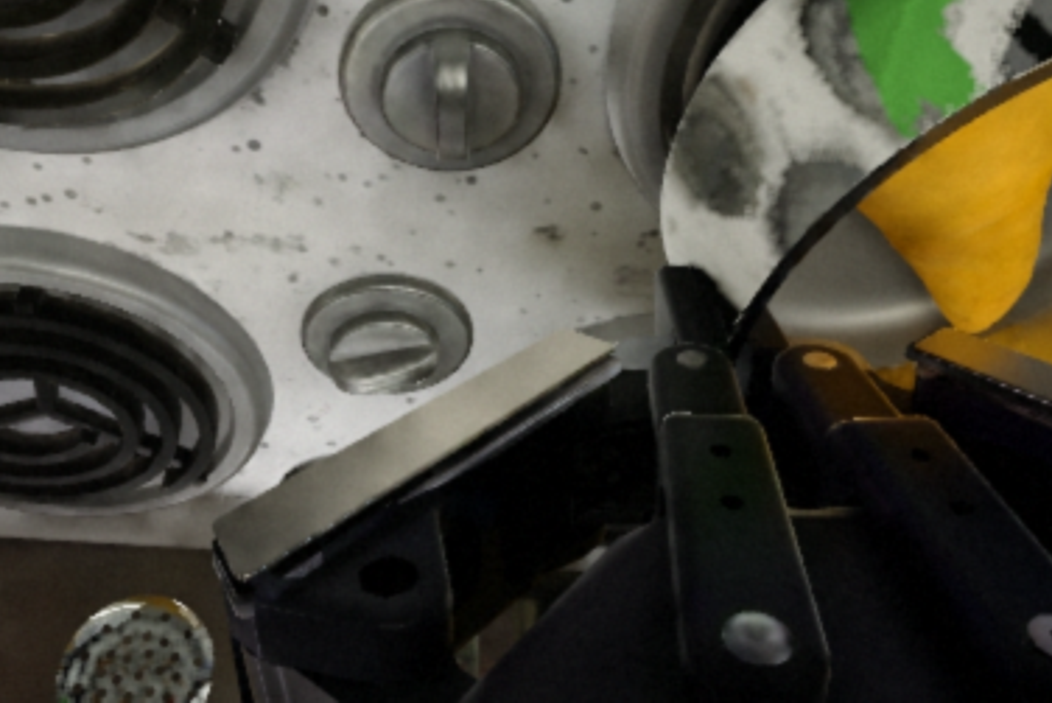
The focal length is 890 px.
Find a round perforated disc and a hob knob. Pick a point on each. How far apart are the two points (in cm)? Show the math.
Round perforated disc: pixel (180, 620), depth: about 28.1 cm
Hob knob: pixel (449, 113), depth: about 20.0 cm
Offset in the image plane: about 17.0 cm
Depth offset = 28.1 - 20.0 = 8.1 cm
Total distance = sqrt(offset in the image plane^2 + depth offset^2) = sqrt(17.0^2 + 8.1^2) = 18.8 cm
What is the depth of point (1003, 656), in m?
0.073
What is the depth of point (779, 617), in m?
0.076
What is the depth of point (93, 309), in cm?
25.2
